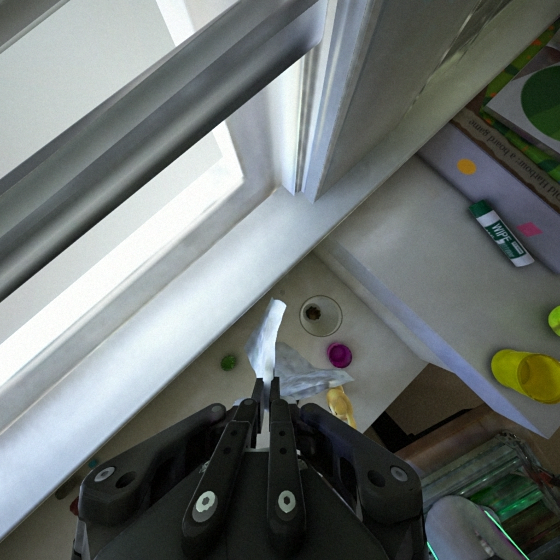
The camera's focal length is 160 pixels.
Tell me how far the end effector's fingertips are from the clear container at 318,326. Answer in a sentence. The gap between the jaw tips and the clear container at 318,326 is about 0.298 meters.
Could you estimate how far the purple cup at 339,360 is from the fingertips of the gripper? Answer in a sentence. The gap from the gripper tips to the purple cup at 339,360 is around 0.361 meters.
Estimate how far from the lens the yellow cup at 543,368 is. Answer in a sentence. The photo places the yellow cup at 543,368 at a depth of 0.219 meters.
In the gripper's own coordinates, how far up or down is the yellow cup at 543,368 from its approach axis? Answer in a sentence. In gripper coordinates, the vertical correction needed to align with the yellow cup at 543,368 is 0.012 meters down.
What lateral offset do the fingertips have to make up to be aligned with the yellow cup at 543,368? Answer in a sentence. In the left-right direction, the yellow cup at 543,368 is displaced from the claw by 0.365 meters to the right.
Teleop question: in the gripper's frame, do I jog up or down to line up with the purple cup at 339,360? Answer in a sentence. For pointing at the purple cup at 339,360, the required vertical shift in the gripper's frame is down.
